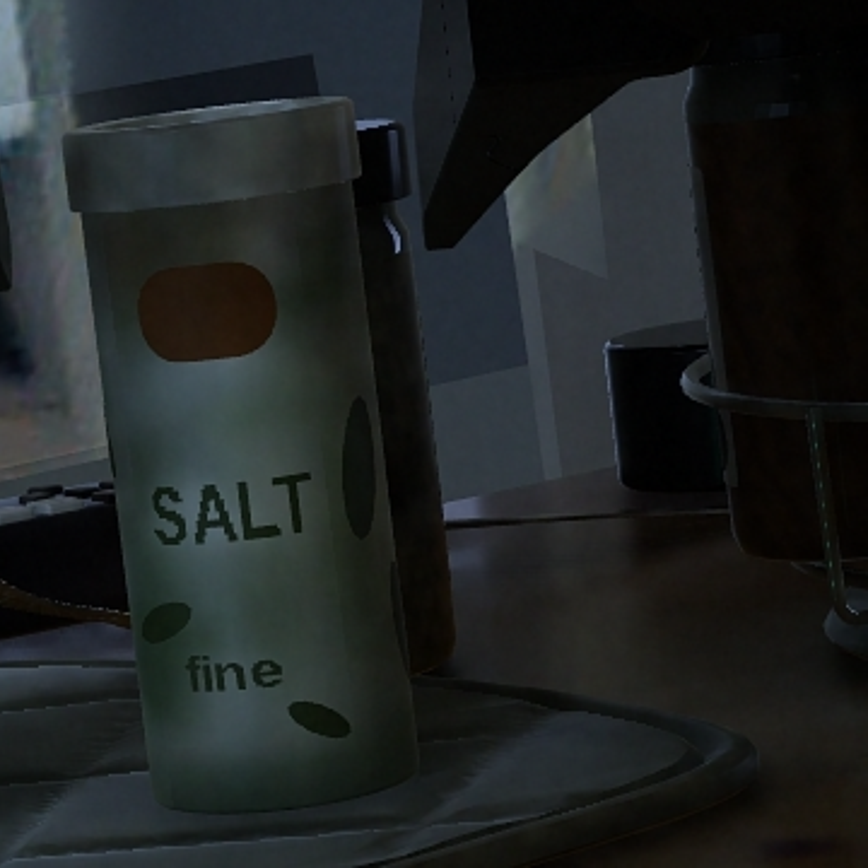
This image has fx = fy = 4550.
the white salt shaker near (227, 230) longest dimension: 0.097 m
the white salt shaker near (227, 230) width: 0.038 m
